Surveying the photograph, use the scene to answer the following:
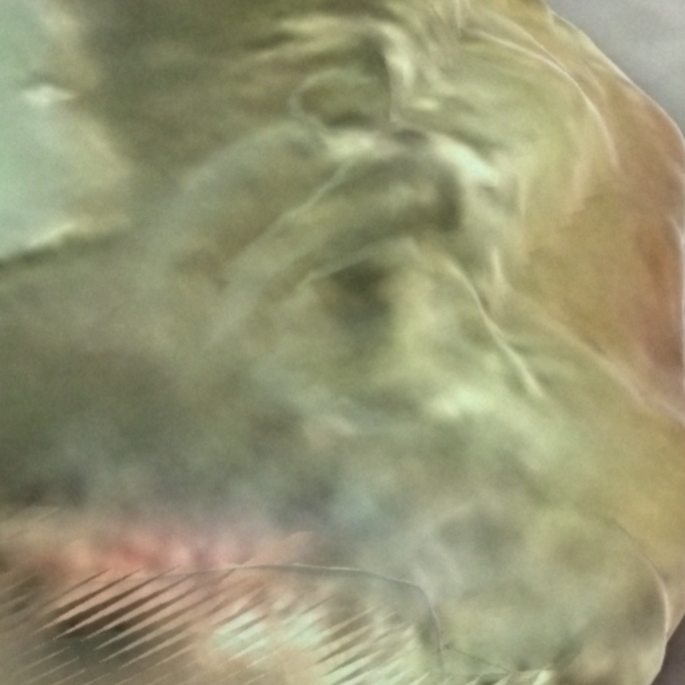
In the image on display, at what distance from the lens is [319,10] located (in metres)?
0.485

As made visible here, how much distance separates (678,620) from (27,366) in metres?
0.059

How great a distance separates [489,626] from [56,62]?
0.212 ft

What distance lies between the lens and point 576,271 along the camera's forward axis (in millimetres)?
487

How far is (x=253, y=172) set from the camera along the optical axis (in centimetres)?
47.1

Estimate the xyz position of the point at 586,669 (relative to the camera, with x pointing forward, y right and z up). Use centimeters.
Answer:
(45.6, 2.0, -2.7)

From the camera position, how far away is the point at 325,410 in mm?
458

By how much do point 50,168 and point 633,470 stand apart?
0.181 feet

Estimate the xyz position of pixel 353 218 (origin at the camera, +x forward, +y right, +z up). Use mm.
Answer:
(470, 1, 10)

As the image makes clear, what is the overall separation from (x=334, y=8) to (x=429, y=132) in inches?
0.60

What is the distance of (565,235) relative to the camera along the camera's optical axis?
489 millimetres

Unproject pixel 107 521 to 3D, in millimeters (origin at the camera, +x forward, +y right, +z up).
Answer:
(451, -19, -14)

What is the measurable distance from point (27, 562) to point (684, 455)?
59mm

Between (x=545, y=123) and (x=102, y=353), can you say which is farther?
(x=545, y=123)

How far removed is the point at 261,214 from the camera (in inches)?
18.45

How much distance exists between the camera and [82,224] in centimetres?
46.5

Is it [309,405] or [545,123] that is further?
[545,123]

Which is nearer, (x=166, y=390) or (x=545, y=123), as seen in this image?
(x=166, y=390)

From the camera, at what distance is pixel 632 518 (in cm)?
46.3

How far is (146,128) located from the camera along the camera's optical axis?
0.472 m

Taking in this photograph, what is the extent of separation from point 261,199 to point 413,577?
0.038 m
